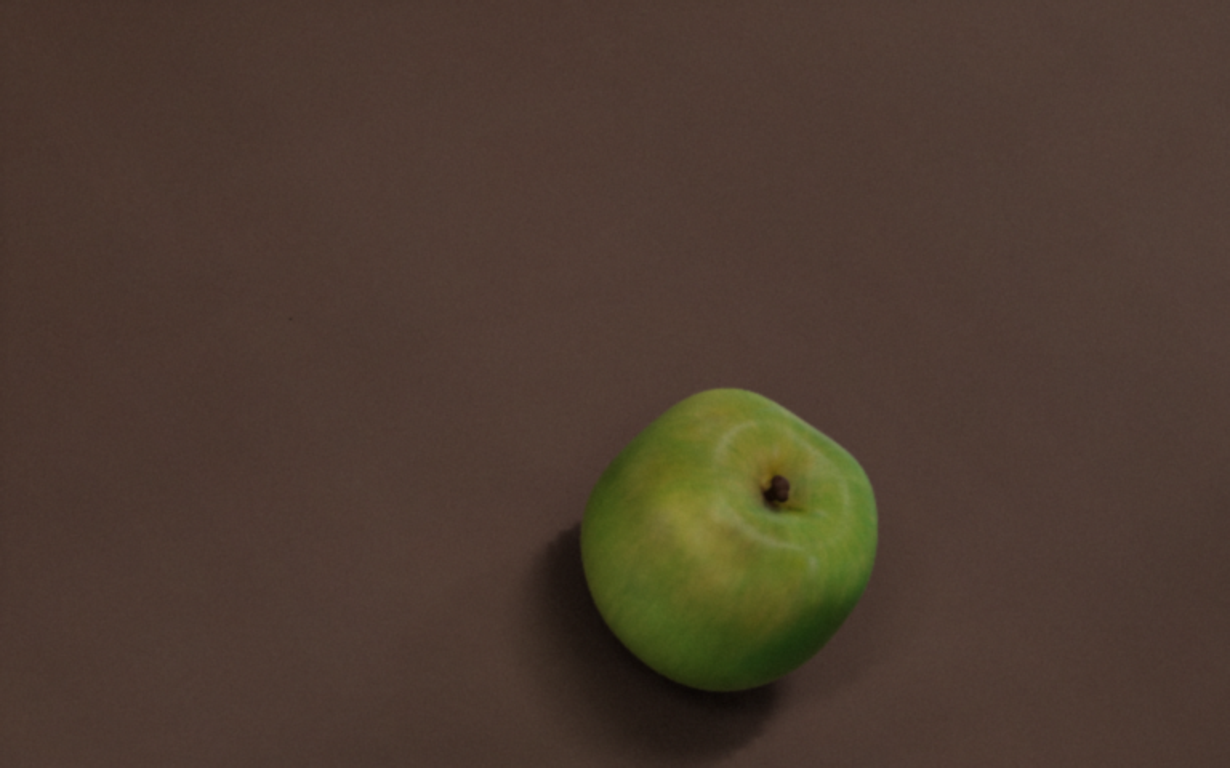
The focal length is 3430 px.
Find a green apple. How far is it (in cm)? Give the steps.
Pixel: (689, 543)
Endpoints: (624, 646), (830, 440)
Span in the image = √((830 − 624)² + (646 − 440)²) = 291 px
True span ≈ 8.3 cm
Distance = focal length × true span ÷ span in the image = 3430 × 8.3 ÷ 291 = 97.8 cm
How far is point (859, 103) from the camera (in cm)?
120.8
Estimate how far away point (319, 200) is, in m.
1.042
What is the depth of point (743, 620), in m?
0.949
